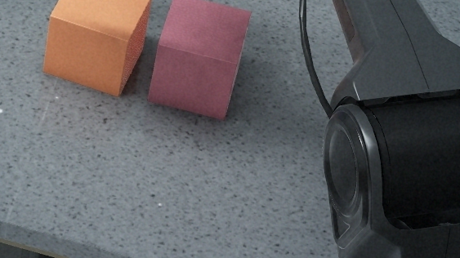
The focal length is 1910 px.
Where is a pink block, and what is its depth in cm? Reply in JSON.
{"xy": [214, 60], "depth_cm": 140.6}
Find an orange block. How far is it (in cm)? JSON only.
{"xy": [101, 37], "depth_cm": 141.3}
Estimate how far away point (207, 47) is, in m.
1.412
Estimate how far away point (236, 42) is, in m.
1.420
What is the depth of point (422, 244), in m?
0.982
